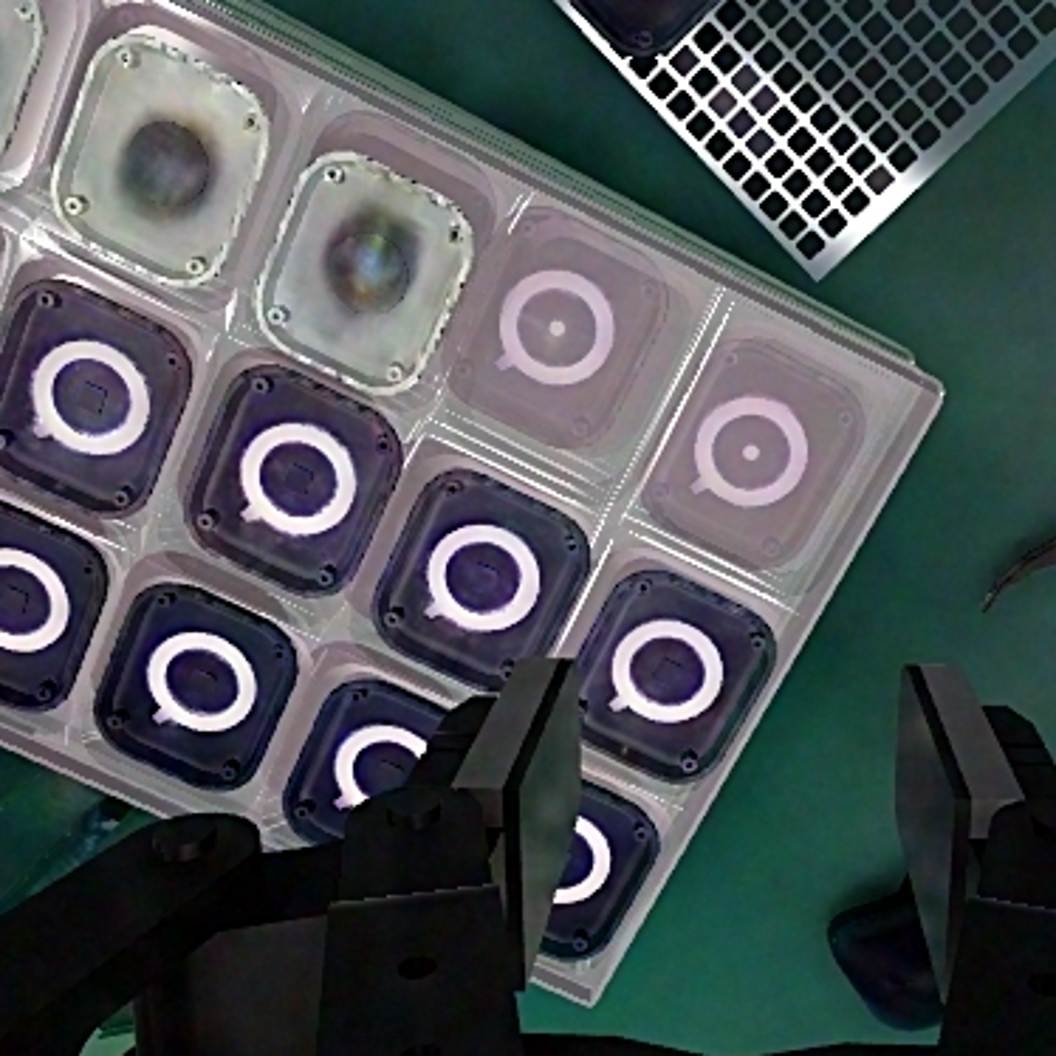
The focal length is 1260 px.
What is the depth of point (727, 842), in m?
0.328
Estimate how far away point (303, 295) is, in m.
0.247
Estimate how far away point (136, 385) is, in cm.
25.3
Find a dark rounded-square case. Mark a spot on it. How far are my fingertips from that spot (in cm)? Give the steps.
Where the fingertips would meet: at (737, 753), depth ≈ 15.2 cm
Dark rounded-square case: at (515, 588), depth ≈ 26.2 cm
Ahead = object depth - fingertip depth = 26.2 - 15.2 = 11.0 cm
Right of the fingertips ≈ -4.3 cm
Down from the fingertips ≈ -1.2 cm
Straight-line distance = sqrt(ahead^2 + right^2 + down^2) = sqrt(11.0^2 + (-4.3)^2 + (-1.2)^2) = 11.9 cm
